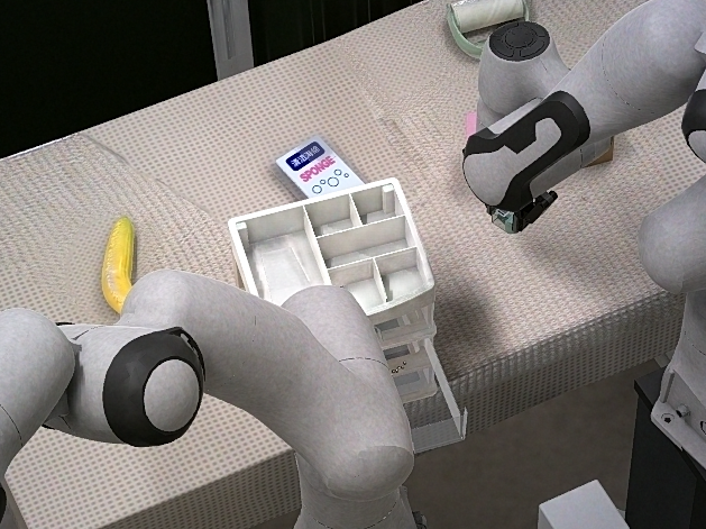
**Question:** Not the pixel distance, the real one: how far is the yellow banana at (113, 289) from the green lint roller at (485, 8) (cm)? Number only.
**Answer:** 68

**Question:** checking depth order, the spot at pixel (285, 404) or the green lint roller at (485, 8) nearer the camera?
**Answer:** spot at pixel (285, 404)

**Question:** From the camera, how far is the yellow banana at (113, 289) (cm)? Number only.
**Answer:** 285

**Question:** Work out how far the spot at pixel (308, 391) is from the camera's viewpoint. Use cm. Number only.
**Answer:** 224

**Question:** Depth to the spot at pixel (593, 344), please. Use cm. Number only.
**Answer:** 287

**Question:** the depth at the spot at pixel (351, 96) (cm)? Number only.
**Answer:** 308

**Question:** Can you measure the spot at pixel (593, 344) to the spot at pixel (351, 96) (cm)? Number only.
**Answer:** 50

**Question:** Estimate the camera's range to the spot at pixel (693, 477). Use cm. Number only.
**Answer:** 274

